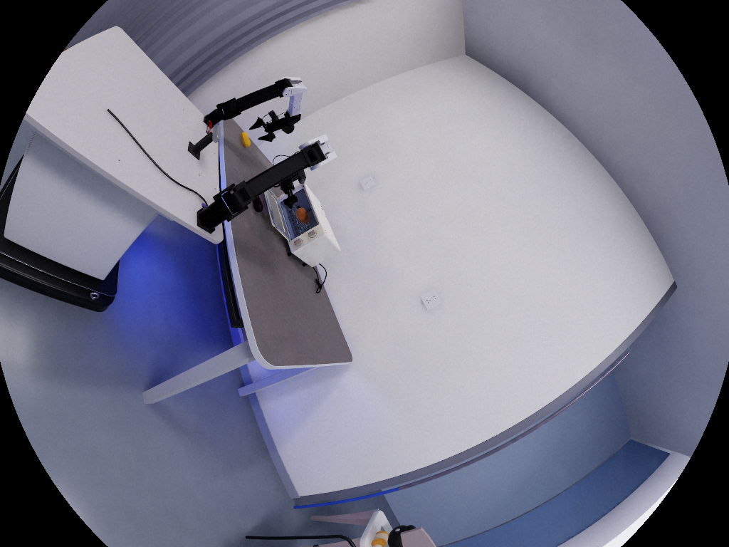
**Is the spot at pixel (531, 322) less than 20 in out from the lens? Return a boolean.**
false

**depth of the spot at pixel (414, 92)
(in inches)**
70.5

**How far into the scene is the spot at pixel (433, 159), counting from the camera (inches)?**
60.5

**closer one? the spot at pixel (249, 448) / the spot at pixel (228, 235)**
spot at pixel (228, 235)

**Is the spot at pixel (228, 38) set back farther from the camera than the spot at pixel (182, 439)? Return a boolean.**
true

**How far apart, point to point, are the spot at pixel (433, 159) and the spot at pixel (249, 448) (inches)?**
82.4

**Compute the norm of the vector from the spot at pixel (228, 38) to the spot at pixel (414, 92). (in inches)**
60.8

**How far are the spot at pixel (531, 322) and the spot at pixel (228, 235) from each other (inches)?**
55.0

